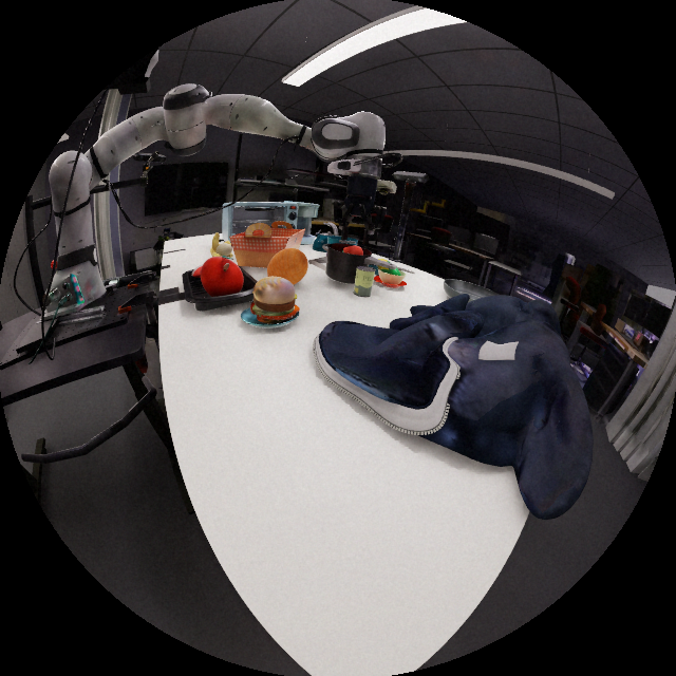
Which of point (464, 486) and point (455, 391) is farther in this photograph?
point (455, 391)

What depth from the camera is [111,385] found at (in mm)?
1004

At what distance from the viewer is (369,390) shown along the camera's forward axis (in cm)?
22.9

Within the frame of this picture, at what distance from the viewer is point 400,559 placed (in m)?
0.11

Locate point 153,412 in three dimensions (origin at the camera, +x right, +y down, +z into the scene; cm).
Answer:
(-64.4, 26.0, 61.8)

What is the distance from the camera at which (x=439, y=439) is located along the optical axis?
19.3 cm

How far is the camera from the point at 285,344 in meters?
0.32

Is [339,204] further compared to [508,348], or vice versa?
[339,204]

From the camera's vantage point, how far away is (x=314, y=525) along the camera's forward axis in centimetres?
12.9

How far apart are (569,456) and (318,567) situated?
8.43 inches

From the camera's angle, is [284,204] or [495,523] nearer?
[495,523]

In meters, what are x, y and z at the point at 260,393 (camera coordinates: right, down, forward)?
(-0.082, 0.059, 0.236)

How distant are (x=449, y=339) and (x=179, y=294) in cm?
52.5

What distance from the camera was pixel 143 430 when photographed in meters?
0.84

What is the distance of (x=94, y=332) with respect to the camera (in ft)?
1.06

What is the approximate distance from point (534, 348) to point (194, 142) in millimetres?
801

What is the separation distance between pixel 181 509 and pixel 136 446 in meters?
0.42
